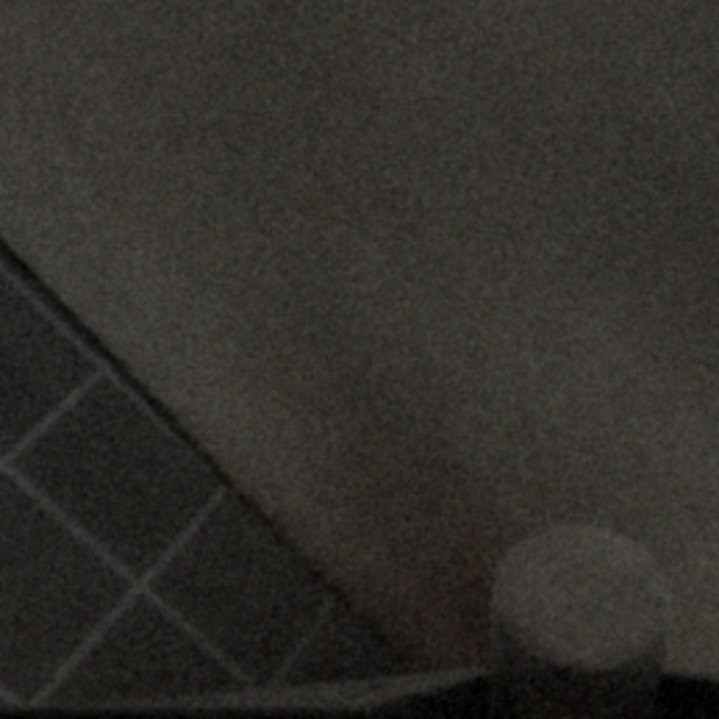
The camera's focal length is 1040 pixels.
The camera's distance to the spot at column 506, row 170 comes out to 17.2 centimeters.
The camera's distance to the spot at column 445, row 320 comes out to 20.8 centimeters.
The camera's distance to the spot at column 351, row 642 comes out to 32.0 centimeters.
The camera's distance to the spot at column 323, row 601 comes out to 31.8 centimeters.
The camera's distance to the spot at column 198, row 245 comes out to 24.4 centimeters.
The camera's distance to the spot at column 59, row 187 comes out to 26.3 centimeters.
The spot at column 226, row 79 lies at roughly 20.0 centimeters from the camera.
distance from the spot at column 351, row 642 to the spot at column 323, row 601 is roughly 1.6 centimeters
